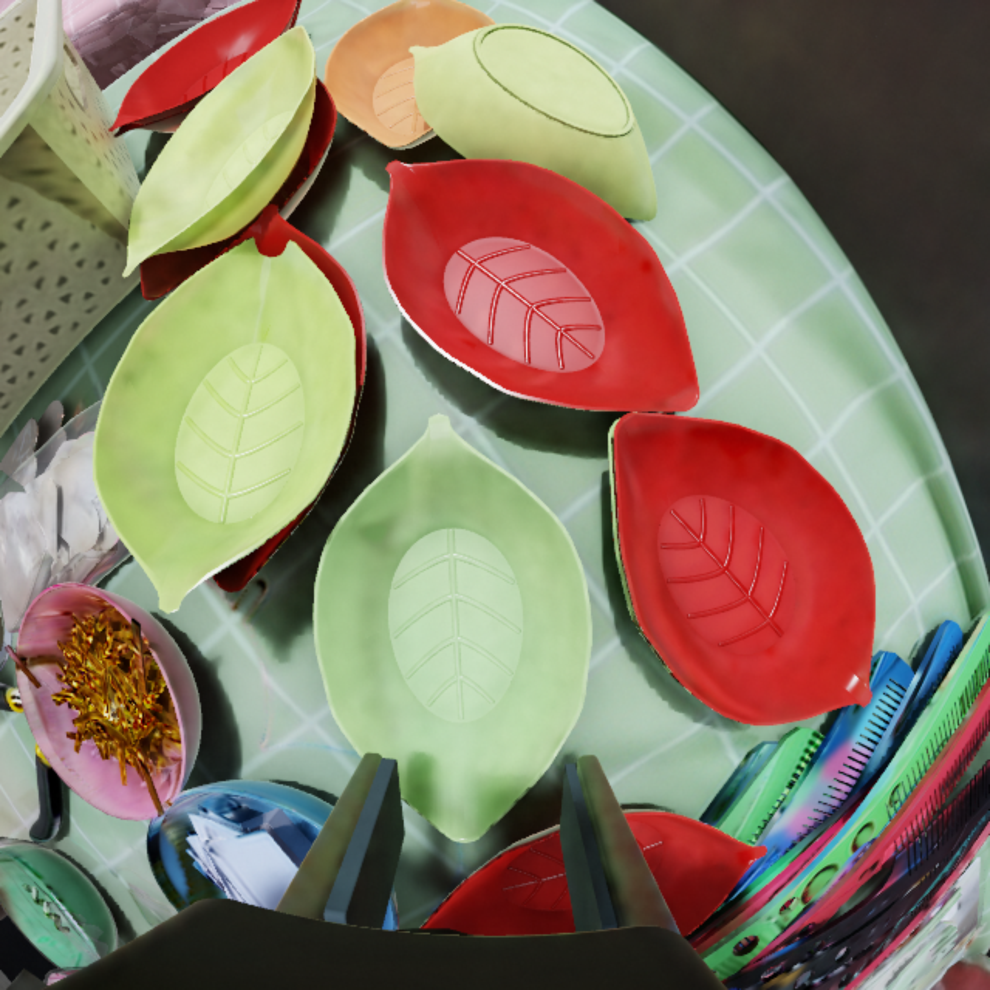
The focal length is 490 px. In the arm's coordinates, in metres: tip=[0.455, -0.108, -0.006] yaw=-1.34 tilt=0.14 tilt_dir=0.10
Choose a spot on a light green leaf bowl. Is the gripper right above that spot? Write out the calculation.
Light green leaf bowl: pixel (419, 549)
Spot straight below the gripper: (481, 717)
Offset right in the picture ≈ -0.019 m
Offset up in the picture ≈ 0.052 m
Picture right, in the arm's axes = (cos(yaw), sin(yaw)) = (cos(-1.34), sin(-1.34)) = (0.229, -0.973)
Picture up, in the arm's axes = (-sin(yaw), cos(yaw)) = (0.973, 0.229)
Move = offset right · picture right + offset up · picture up = -0.019 · (0.229, -0.973) + 0.052 · (0.973, 0.229) = (0.046, 0.030) m
Goal = tip + move = (0.455, -0.108) + (0.046, 0.030) = (0.501, -0.078) m
Distance to move = √(0.046² + 0.030²) = 0.055 m
Lined up (within 0.02 m)? 0.055 ≥ 0.02, so no
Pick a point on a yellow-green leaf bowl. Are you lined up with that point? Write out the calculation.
Yellow-green leaf bowl: pixel (491, 82)
Spot straight below the gripper: (481, 717)
Offset right in the picture ≈ 0.001 m
Offset up in the picture ≈ 0.193 m
Picture right, in the arm's axes = (cos(yaw), sin(yaw)) = (cos(-1.34), sin(-1.34)) = (0.229, -0.973)
Picture up, in the arm's axes = (-sin(yaw), cos(yaw)) = (0.973, 0.229)
Move = offset right · picture right + offset up · picture up = 0.001 · (0.229, -0.973) + 0.193 · (0.973, 0.229) = (0.188, 0.043) m
Goal = tip + move = (0.455, -0.108) + (0.188, 0.043) = (0.643, -0.065) m
Distance to move = √(0.188² + 0.043²) = 0.193 m
Lined up (within 0.02 m)? 0.193 ≥ 0.02, so no
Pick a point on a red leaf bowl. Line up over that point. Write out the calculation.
Red leaf bowl: pixel (551, 251)
Spot straight below the gripper: (481, 717)
Offset right in the picture ≈ 0.022 m
Offset up in the picture ≈ 0.151 m
Picture right, in the arm's axes = (cos(yaw), sin(yaw)) = (cos(-1.34), sin(-1.34)) = (0.229, -0.973)
Picture up, in the arm's axes = (-sin(yaw), cos(yaw)) = (0.973, 0.229)
Move = offset right · picture right + offset up · picture up = 0.022 · (0.229, -0.973) + 0.151 · (0.973, 0.229) = (0.152, 0.013) m
Goal = tip + move = (0.455, -0.108) + (0.152, 0.013) = (0.607, -0.095) m
Distance to move = √(0.152² + 0.013²) = 0.153 m
Lined up already (within 0.02 m)? 0.153 ≥ 0.02, so no
